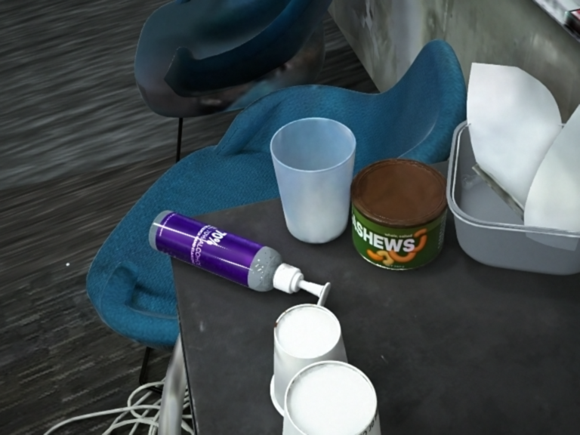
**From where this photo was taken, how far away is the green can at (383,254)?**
70.6 cm.

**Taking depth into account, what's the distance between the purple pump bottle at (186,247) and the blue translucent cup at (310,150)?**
17.6 cm.

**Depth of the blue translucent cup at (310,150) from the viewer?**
75.2 cm.

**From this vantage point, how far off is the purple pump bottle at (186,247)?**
71.4 cm.

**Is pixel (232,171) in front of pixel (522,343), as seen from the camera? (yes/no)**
No.

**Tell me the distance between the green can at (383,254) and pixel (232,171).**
87.6 cm.

